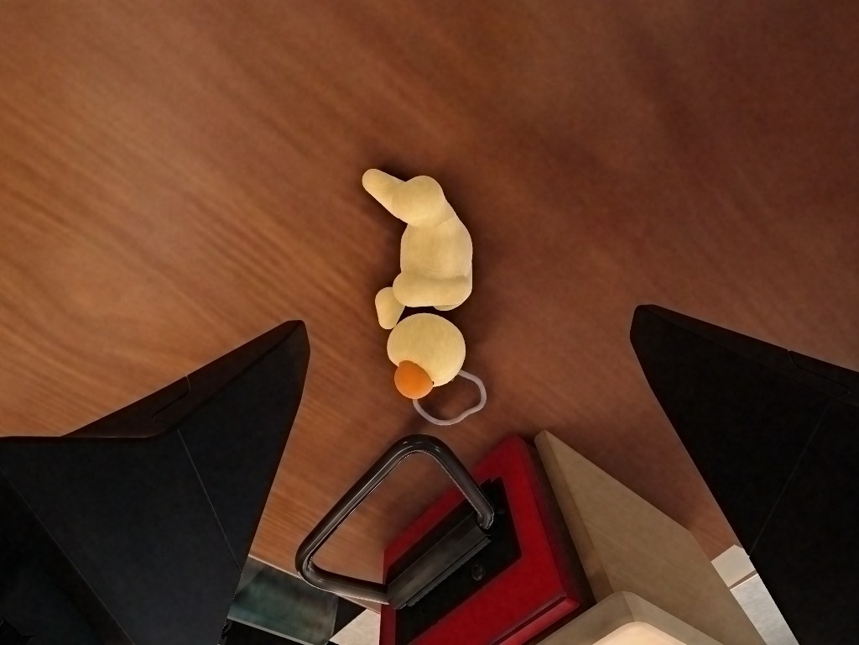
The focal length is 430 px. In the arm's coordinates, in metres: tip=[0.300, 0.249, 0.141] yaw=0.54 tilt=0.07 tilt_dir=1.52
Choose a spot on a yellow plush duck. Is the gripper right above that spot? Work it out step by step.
Yellow plush duck: at (424, 207)
Where the gripper would land: (451, 270)
Offset right in the picture ≈ -0.008 m
Offset up in the picture ≈ 0.025 m
Picture right, in the arm's axes = (cos(yaw), sin(yaw)) = (cos(0.54), sin(0.54)) = (0.858, 0.514)
Picture up, in the arm's axes = (-sin(yaw), cos(yaw)) = (-0.514, 0.858)
Move = offset right × picture right + offset up × picture up = -0.008 × (0.858, 0.514) + 0.025 × (-0.514, 0.858) = (-0.020, 0.017) m
Goal = tip + move = (0.300, 0.249) + (-0.020, 0.017) = (0.280, 0.266) m
Length of the move = √((-0.020)² + 0.017²) = 0.026 m
Lined up (within 0.02 m)? 0.026 ≥ 0.02, so no
